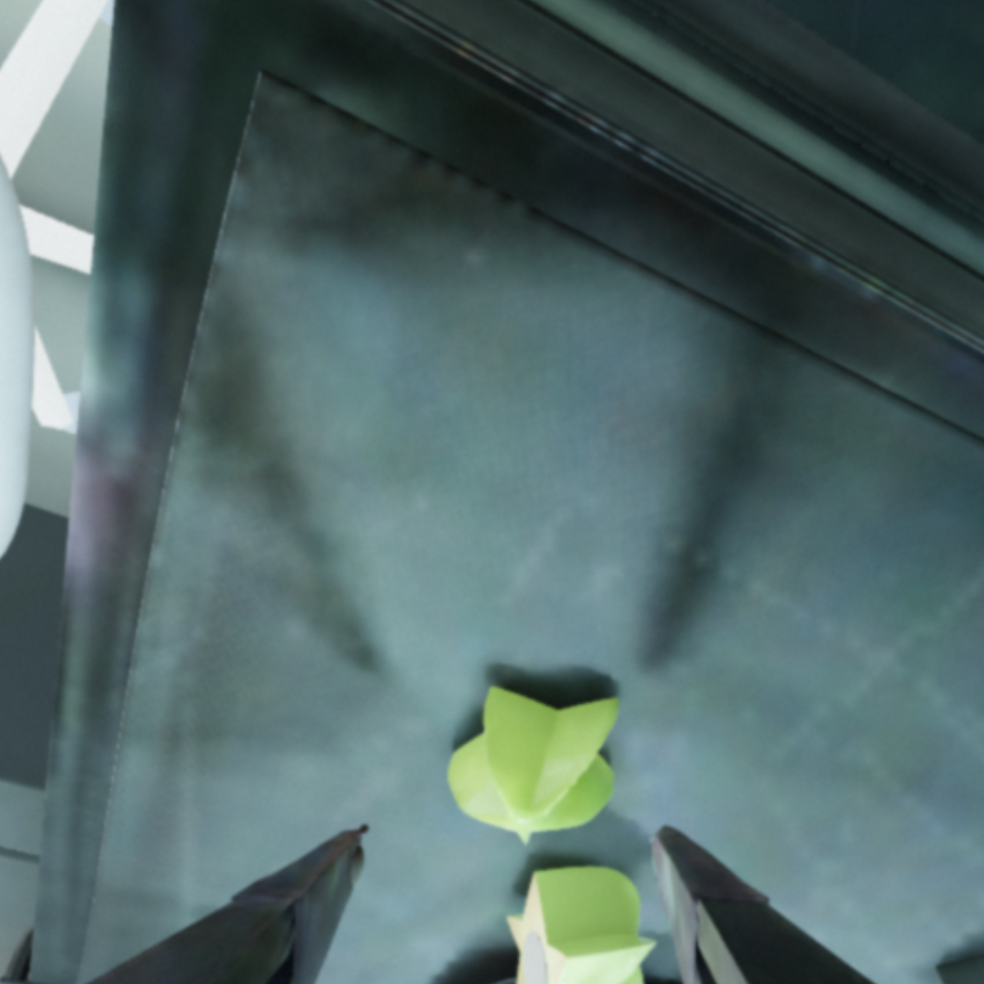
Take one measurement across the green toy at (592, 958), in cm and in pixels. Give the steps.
Physical span ≈ 3.8 cm
Edges: (519, 958), (643, 958)
Span in pixels = 643 - 519 = 124 px
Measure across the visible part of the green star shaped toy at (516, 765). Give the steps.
Physical span ≈ 4.5 cm
Edges: (451, 760), (613, 774)
Span in pixels = √((613 - 451)² + (774 - 760)²) = 163 px
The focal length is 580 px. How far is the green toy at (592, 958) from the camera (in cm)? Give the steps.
Depth = focal length × physical span / span in pixels = 580 × 3.8 / 124 = 17.8 cm
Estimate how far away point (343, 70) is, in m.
0.090
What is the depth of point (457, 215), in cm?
9.8
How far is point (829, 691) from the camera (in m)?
0.151
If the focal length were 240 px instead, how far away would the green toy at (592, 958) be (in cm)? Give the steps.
Depth = focal length × physical span / span in pixels = 240 × 3.8 / 124 = 7.4 cm
